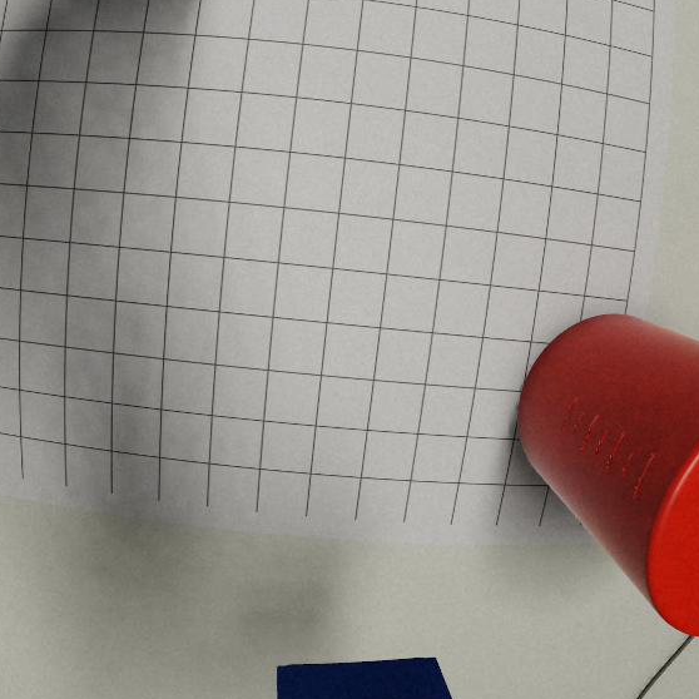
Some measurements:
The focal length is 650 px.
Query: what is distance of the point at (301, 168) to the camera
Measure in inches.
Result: 8 inches
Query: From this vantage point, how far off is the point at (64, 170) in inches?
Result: 7 inches
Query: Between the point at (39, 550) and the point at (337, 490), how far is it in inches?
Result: 5 inches
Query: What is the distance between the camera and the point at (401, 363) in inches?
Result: 8 inches
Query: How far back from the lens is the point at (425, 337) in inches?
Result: 8 inches
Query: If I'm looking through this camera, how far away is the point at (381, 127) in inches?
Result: 8 inches
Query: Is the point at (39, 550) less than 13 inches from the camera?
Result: yes
